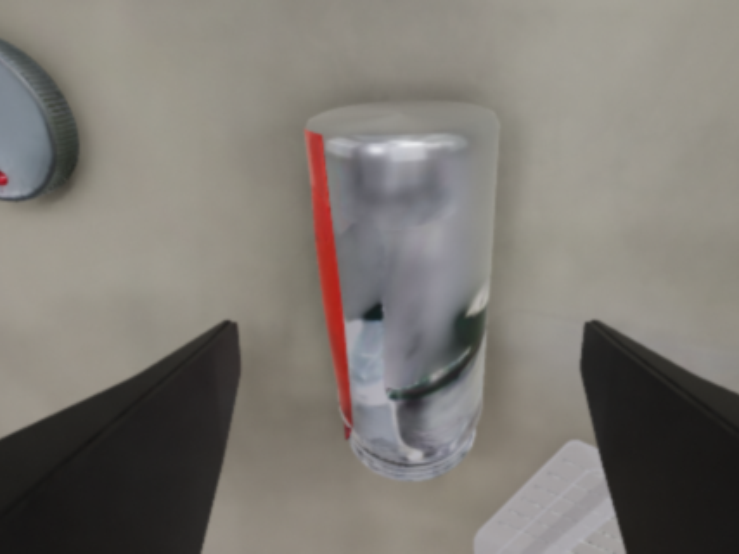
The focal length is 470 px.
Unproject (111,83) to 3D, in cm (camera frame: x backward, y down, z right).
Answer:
(-15.4, -6.1, -8.1)

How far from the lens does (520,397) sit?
189 mm

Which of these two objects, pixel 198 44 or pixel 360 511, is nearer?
pixel 198 44

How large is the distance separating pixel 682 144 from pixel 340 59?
0.104 meters

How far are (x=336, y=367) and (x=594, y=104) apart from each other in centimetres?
10.9

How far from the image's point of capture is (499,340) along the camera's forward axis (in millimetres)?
177

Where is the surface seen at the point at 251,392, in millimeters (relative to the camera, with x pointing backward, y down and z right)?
(-210, 51, -51)

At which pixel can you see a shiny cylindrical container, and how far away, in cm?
(391, 175), 10.3 cm

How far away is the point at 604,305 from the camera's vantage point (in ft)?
0.535

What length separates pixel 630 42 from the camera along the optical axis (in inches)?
4.89

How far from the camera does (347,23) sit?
13.4 centimetres

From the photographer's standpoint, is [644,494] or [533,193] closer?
[644,494]

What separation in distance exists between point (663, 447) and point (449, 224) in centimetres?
6.3

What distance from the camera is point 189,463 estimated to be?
0.266 ft

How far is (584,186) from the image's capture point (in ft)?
0.474

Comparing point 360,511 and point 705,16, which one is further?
point 360,511

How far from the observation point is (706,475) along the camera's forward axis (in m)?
0.060

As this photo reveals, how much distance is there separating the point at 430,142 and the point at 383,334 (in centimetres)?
5.3
